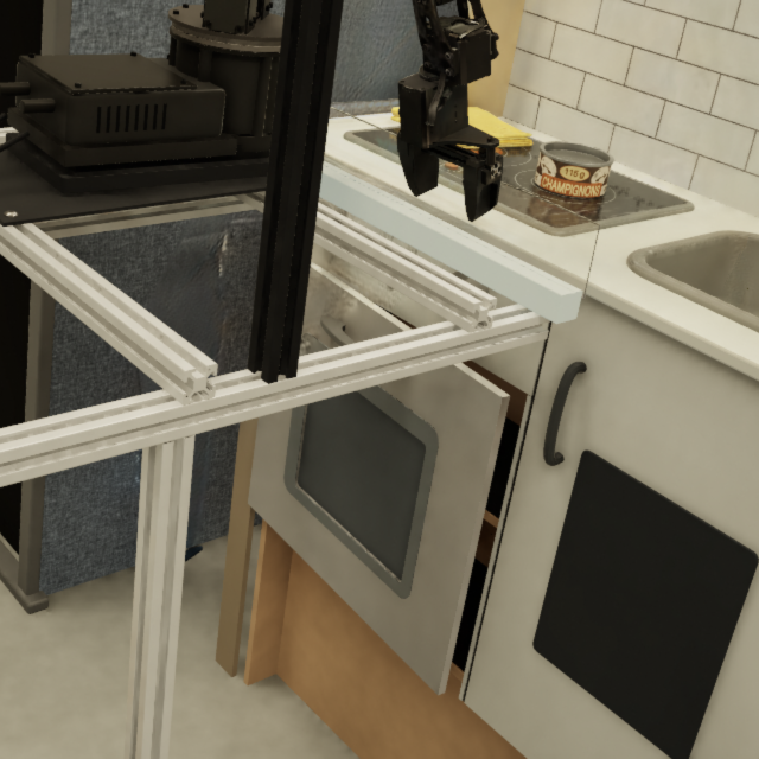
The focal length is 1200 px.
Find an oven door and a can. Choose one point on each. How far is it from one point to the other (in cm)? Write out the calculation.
Oven door: pixel (352, 477), depth ≈ 115.6 cm
Can: pixel (585, 182), depth ≈ 104.2 cm
Difference in the image plane ≈ 33.1 cm
Depth difference = 115.6 − 104.2 = 11.4 cm
Distance = √(difference in the image plane² + depth difference²) = √(33.1² + 11.4²) = 35.0 cm
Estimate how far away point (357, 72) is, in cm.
142.0
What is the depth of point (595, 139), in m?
1.196
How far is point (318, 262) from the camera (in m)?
1.152
